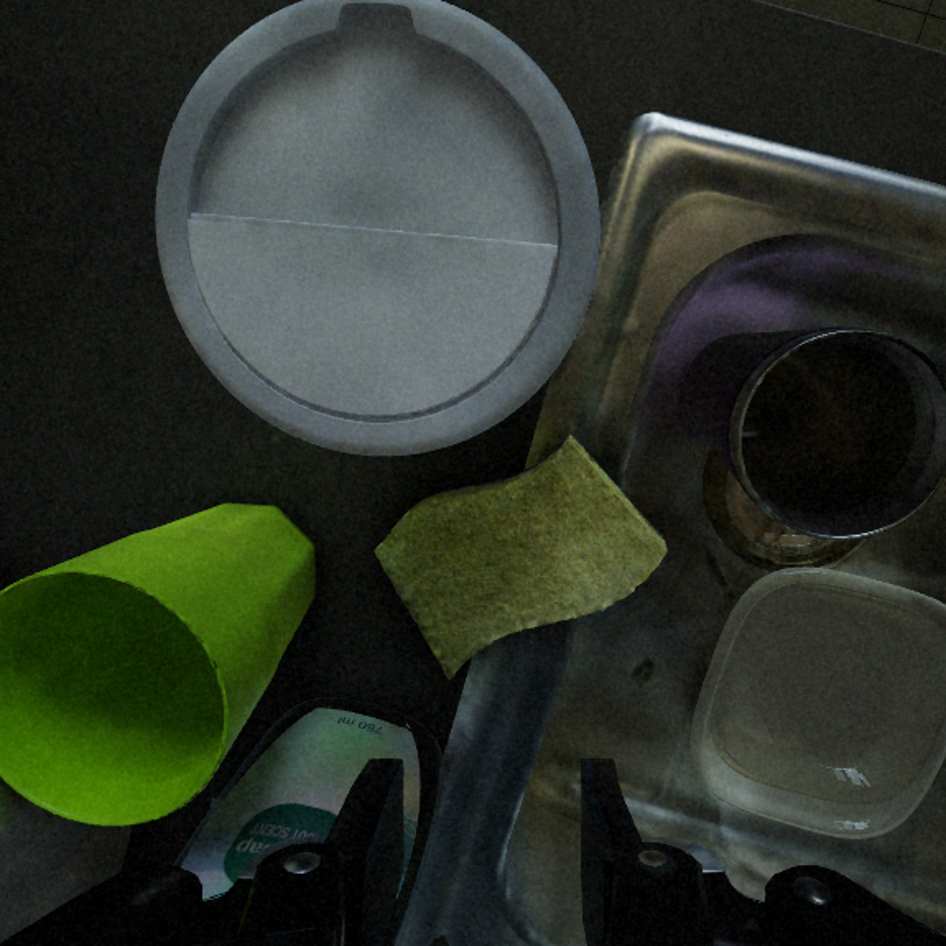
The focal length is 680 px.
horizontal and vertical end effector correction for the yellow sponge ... 1.4 cm right and 3.1 cm up
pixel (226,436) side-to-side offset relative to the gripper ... 12.7 cm left
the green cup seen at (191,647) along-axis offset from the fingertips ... 16.4 cm
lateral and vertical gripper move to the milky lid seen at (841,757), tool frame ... 21.3 cm right and 9.9 cm down
